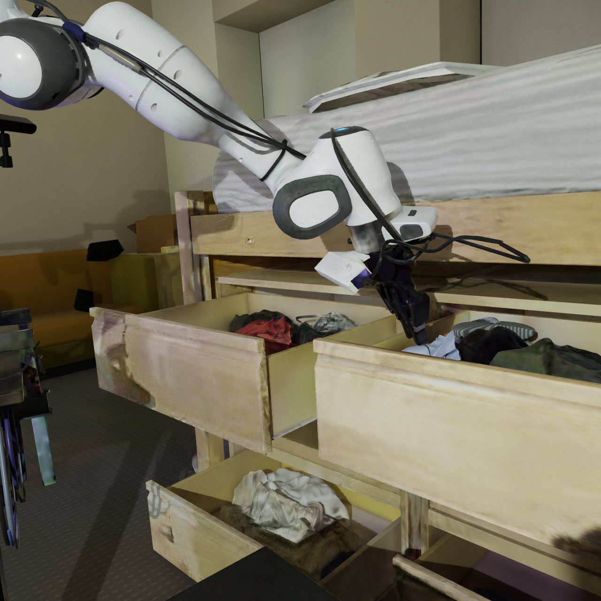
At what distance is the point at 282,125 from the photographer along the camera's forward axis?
1249 millimetres

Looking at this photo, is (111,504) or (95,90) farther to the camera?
(111,504)

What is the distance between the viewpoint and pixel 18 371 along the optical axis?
28.84 inches

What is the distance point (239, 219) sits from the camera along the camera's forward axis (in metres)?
1.364

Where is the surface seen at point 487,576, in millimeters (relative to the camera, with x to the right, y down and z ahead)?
(442, 653, 1259)

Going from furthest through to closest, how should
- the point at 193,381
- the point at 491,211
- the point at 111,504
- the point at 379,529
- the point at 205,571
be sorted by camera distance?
1. the point at 111,504
2. the point at 379,529
3. the point at 205,571
4. the point at 193,381
5. the point at 491,211

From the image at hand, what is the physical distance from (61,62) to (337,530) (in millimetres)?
1207

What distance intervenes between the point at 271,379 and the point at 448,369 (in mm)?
335

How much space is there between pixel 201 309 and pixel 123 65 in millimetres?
893

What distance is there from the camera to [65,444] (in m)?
2.316

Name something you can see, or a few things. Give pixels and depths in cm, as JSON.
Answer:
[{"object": "drawer", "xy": [373, 393], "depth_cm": 77.7}]

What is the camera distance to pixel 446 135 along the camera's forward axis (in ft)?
3.013

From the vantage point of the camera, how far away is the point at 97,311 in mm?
1257

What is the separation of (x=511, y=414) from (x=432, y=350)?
24.9 cm

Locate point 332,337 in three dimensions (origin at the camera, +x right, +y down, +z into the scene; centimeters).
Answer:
(6.1, 7.1, 102.2)

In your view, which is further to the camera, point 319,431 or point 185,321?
point 185,321

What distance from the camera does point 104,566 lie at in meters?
1.481

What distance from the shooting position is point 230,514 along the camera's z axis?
1.510 meters
